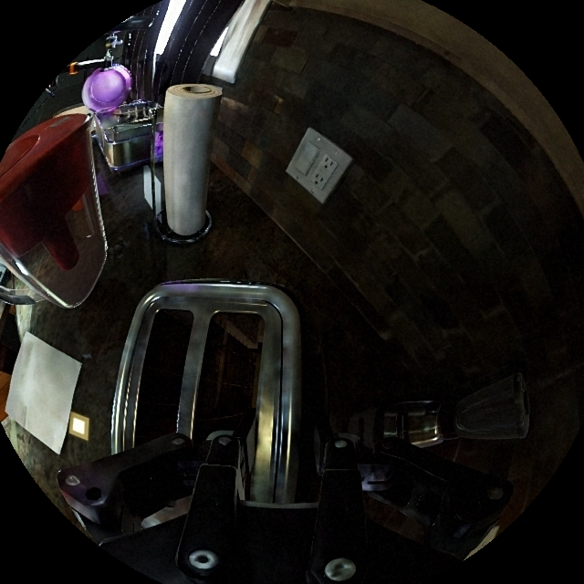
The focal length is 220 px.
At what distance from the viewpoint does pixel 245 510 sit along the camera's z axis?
38 mm

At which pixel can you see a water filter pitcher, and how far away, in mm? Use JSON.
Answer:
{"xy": [61, 271], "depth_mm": 177}

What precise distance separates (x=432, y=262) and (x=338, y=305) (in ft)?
0.737

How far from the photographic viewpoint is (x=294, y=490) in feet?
0.267

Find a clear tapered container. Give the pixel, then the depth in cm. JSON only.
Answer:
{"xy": [509, 407], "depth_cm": 16.0}

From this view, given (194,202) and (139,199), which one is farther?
(139,199)

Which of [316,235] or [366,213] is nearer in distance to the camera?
[366,213]

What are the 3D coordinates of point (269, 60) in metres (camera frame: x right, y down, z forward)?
(-0.048, -0.500, 0.284)

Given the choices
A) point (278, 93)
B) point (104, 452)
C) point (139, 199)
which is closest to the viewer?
point (104, 452)

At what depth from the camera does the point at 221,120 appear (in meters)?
0.458

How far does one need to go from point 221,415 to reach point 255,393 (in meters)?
0.041

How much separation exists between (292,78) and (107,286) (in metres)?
0.530

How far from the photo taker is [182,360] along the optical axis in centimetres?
17.6

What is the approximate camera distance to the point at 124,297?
0.299 metres

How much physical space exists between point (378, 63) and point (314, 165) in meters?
0.239

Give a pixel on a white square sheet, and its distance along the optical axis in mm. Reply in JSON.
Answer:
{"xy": [65, 371], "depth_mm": 194}

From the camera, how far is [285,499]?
0.255ft

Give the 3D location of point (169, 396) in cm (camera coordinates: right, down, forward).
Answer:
(-10.3, 8.7, 15.0)

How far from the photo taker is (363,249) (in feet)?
1.364

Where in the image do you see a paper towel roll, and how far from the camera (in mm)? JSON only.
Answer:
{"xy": [186, 113], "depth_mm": 190}

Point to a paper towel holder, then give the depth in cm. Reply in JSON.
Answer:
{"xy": [155, 223], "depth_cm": 36.7}

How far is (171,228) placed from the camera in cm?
39.4
